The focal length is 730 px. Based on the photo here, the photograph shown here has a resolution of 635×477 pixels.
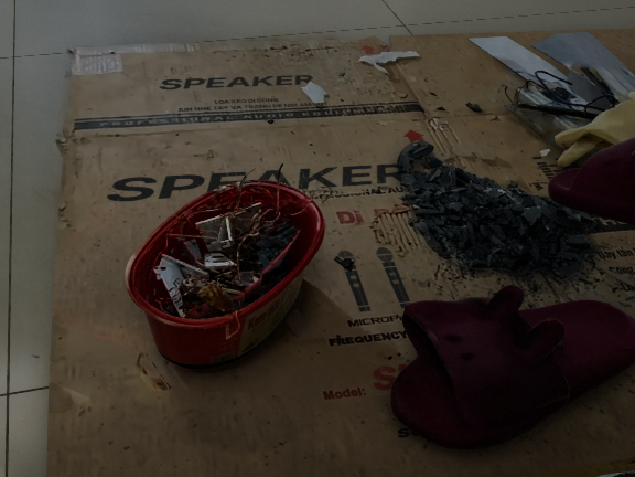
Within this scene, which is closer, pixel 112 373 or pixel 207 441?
pixel 207 441

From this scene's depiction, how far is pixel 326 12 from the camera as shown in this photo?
119.9 centimetres

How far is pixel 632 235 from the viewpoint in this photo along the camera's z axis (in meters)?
0.811

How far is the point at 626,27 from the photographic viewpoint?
1229mm

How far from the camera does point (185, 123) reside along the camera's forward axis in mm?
915

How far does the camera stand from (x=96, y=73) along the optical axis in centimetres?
99.2

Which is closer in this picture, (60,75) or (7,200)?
(7,200)

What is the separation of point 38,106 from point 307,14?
0.474 meters

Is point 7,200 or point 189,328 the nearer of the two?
point 189,328

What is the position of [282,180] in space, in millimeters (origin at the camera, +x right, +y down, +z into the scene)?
(-40, -67, 840)

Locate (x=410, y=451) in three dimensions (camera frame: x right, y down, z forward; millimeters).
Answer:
(74, 170, 585)

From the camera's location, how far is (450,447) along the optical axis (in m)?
0.585

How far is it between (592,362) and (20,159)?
2.149ft

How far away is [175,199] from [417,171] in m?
0.286

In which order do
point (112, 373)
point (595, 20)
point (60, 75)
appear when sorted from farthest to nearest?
point (595, 20)
point (60, 75)
point (112, 373)

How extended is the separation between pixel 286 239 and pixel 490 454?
0.253 meters

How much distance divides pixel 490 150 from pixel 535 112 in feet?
0.282

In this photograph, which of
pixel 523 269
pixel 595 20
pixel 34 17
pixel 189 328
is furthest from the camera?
pixel 595 20

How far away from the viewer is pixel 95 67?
3.292ft

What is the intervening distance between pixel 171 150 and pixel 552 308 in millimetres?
466

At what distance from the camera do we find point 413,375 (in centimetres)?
62.0

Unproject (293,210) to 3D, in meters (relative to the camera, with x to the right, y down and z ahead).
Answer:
(-0.023, -0.027, 0.700)

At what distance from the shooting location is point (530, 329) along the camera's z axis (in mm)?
600
